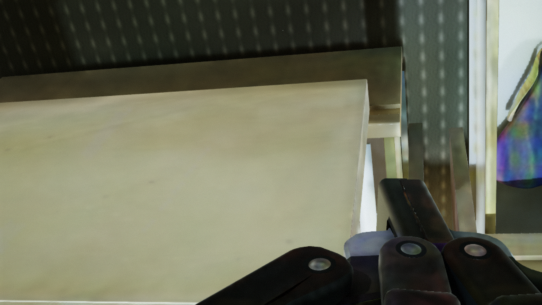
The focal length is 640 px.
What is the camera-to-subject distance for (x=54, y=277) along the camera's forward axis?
237mm

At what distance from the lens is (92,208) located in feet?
0.893

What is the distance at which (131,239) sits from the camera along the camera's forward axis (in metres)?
0.250

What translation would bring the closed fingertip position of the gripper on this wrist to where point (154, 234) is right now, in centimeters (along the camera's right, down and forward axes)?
(-7.9, 1.6, 7.9)

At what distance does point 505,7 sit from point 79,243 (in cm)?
67.5

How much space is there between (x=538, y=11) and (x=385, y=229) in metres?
0.713

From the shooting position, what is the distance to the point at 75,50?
982mm

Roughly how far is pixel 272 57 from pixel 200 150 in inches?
23.91

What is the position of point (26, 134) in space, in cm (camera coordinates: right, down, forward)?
(-13.0, -1.0, 34.2)

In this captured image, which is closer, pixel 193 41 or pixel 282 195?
pixel 282 195

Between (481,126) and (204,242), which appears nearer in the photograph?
(204,242)

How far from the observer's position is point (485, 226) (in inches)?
31.13

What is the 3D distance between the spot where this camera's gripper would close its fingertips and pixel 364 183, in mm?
172

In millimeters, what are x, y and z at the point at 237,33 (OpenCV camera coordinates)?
(-48, -171, 921)

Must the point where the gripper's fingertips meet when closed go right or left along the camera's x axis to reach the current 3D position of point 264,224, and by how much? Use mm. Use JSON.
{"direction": "left", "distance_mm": 37}

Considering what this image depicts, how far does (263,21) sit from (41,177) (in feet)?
2.103

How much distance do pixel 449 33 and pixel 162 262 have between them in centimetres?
72.1

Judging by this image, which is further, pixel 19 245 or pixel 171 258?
pixel 19 245

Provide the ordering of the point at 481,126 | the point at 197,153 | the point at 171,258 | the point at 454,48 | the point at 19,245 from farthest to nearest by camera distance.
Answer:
the point at 454,48, the point at 481,126, the point at 197,153, the point at 19,245, the point at 171,258

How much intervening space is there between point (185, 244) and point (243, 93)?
122 mm

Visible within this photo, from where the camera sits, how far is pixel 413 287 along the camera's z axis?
0.361ft

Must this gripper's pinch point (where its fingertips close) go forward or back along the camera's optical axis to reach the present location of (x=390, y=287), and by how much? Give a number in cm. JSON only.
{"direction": "back", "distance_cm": 6.1}

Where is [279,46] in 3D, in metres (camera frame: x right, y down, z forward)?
(0.013, -0.152, 0.921)

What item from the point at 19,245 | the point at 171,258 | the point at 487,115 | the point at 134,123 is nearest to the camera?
the point at 171,258

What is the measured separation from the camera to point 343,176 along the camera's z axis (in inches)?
10.37

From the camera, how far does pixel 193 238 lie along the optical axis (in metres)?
0.244

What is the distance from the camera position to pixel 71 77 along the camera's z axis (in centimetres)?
94.7
